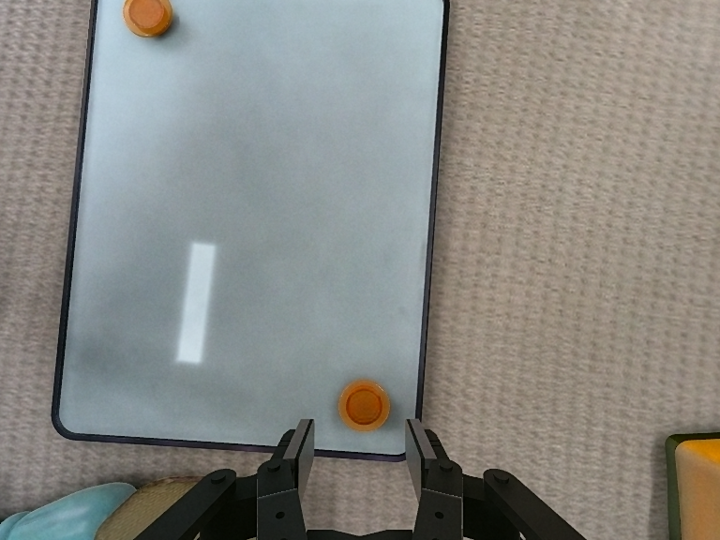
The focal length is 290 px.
the small orange disc at (362, 396) depth estimate: 7 in
the point at (232, 301) depth estimate: 7 in
the point at (378, 164) depth estimate: 7 in
the point at (259, 283) depth estimate: 7 in
the point at (162, 262) depth estimate: 7 in
the point at (40, 525) depth estimate: 6 in
